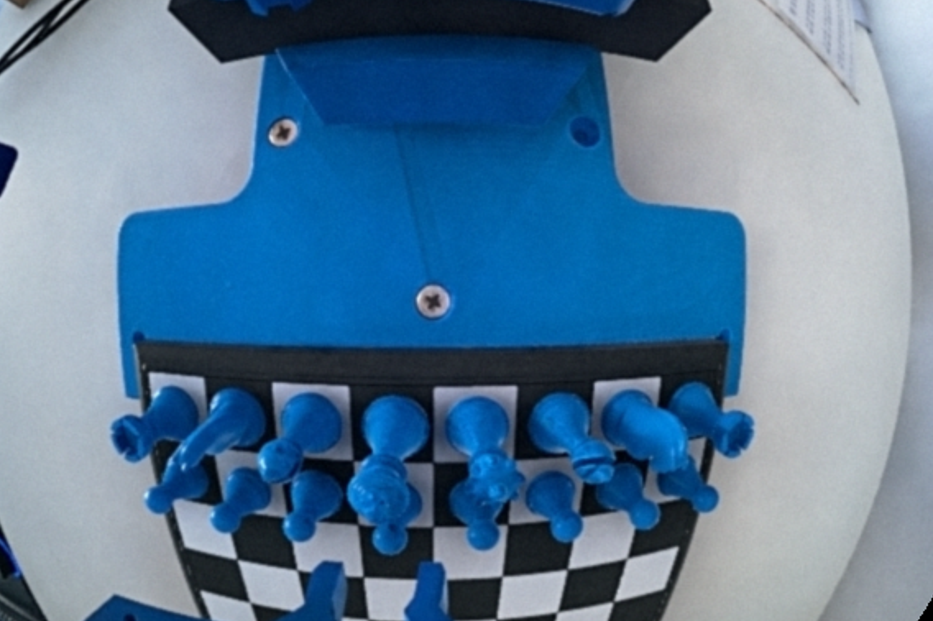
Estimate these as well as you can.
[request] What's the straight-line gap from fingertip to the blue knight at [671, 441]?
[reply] About 61mm
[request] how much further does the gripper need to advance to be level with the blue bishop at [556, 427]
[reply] About 23mm
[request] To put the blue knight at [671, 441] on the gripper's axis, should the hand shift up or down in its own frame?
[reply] Up
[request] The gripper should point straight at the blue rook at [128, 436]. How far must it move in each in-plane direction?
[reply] 77mm left and 21mm up
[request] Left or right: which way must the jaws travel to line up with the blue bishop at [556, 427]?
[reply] Right
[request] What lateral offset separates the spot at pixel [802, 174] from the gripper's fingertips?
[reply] 160mm right
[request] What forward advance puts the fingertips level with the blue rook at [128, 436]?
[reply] About 12mm
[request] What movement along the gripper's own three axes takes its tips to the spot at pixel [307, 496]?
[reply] 30mm left, 5mm up and 23mm forward
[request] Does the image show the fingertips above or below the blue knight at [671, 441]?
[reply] Below
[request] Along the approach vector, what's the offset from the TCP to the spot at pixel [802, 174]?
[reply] About 49mm
